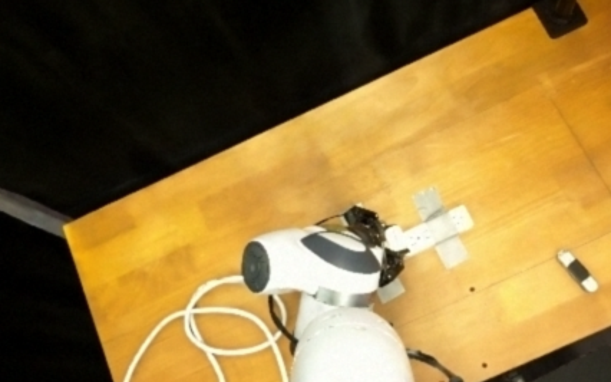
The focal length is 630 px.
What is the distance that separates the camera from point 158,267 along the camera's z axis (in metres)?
1.21

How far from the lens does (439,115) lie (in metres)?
1.22

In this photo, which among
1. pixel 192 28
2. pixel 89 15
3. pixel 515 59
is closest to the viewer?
pixel 89 15

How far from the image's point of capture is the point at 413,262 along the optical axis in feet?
3.75

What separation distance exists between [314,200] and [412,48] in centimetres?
37.1

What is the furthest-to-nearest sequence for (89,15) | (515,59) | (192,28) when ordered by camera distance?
(515,59) → (192,28) → (89,15)

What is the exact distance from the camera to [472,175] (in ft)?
3.85

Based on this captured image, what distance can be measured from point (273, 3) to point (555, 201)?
60.9cm

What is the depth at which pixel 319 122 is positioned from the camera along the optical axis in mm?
1248

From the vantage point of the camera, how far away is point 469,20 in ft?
4.21

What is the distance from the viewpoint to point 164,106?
43.74 inches

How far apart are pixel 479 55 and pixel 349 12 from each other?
1.021ft

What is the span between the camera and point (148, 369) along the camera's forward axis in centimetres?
115.8

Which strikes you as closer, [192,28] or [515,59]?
[192,28]

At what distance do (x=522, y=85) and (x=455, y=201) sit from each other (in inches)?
10.27

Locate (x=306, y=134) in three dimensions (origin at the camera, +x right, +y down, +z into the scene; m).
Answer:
(0.001, -0.110, 1.245)

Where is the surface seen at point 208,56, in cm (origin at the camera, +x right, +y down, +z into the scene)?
(-15.7, -21.6, 103.3)

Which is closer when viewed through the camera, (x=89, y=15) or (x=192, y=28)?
(x=89, y=15)

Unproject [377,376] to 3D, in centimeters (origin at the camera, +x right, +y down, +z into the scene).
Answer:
(5.6, 14.3, 47.3)

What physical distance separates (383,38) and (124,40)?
514 mm

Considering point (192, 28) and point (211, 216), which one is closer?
point (192, 28)

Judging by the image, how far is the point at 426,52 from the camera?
4.371 feet

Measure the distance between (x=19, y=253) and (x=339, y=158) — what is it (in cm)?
61.2
